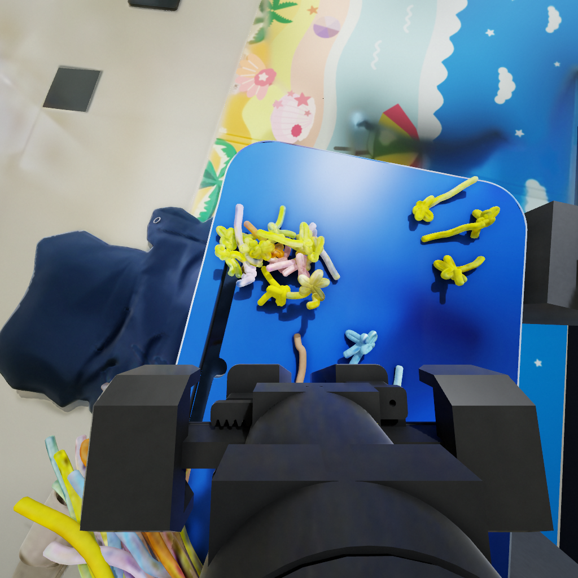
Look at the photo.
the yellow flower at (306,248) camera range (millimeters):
219
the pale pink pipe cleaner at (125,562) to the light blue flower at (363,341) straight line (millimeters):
289
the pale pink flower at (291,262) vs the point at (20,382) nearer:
pale pink flower at (291,262)
